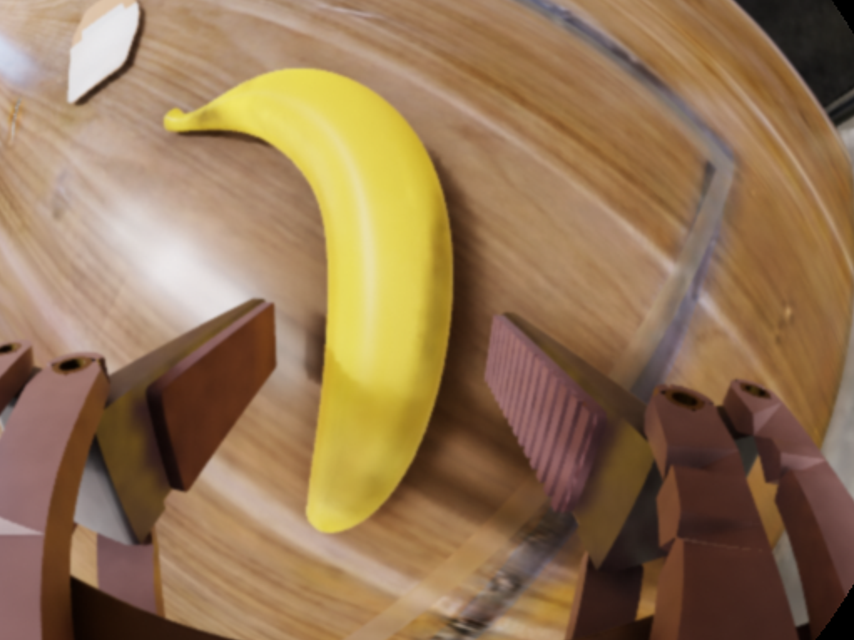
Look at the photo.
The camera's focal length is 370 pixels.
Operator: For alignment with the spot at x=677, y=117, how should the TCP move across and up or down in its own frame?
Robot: right 15.0 centimetres and up 9.7 centimetres
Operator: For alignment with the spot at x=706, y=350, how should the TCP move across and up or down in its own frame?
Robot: right 14.6 centimetres and down 1.5 centimetres
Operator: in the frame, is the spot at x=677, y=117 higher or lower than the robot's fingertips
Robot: higher
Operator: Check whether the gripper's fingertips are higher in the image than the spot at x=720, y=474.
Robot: yes
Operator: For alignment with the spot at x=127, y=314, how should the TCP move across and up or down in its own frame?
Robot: left 10.2 centimetres and up 0.2 centimetres
